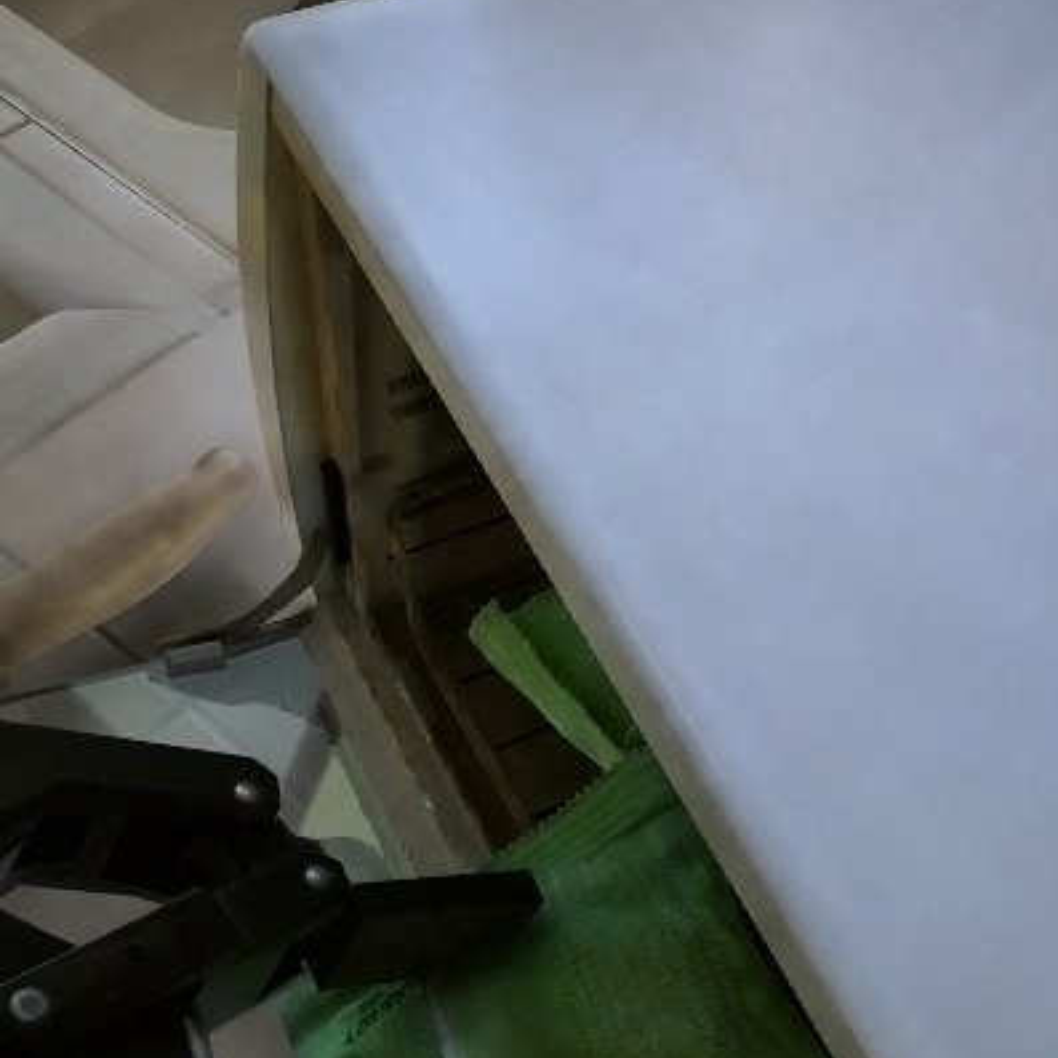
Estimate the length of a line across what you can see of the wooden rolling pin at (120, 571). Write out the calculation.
Physical size ≈ 2.2 cm
Endpoints: (90, 530), (141, 599)
Size in pixels = √((141 − 90)² + (599 − 530)²) = 86 px
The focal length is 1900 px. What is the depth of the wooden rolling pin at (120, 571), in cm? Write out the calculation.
Distance from the camera = focal length × physical size ÷ size in pixels = 1900 × 2.2 ÷ 86 = 48.6 cm
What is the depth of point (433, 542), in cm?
46.2
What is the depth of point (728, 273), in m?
0.334
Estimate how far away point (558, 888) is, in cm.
34.8
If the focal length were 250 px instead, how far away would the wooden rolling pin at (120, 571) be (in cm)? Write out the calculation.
Distance from the camera = focal length × physical size ÷ size in pixels = 250 × 2.2 ÷ 86 = 6.4 cm
